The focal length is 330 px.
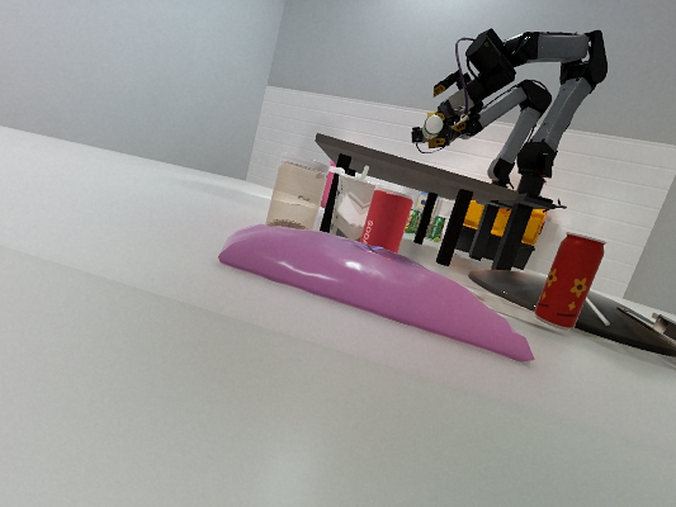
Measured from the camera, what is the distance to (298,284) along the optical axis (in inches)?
13.31

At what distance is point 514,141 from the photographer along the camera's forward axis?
3.699ft

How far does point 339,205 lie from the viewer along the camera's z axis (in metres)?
0.588

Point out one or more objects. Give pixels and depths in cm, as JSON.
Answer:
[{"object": "clear jar", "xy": [287, 198], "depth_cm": 57.8}, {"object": "red can", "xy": [572, 275], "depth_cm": 45.4}, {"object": "purple bag", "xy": [305, 265], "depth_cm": 35.5}]

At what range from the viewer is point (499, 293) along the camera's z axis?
0.599 meters

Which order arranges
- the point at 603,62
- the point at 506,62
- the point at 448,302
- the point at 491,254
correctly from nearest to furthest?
the point at 448,302 < the point at 506,62 < the point at 603,62 < the point at 491,254

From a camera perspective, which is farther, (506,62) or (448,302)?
(506,62)

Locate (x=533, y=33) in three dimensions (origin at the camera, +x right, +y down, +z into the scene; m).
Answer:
(0.456, -0.513, 0.734)

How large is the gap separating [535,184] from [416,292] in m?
0.729

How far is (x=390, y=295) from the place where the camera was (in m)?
0.332

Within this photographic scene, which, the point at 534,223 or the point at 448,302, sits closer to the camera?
the point at 448,302

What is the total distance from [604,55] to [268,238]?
3.302ft

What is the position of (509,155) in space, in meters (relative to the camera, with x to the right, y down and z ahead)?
(0.613, -0.351, 1.131)

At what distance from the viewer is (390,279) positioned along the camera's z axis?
1.166ft

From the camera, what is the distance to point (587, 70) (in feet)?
2.651

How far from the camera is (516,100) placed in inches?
43.55

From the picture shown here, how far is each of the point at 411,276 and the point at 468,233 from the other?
3.792 feet

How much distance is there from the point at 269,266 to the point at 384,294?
123 millimetres
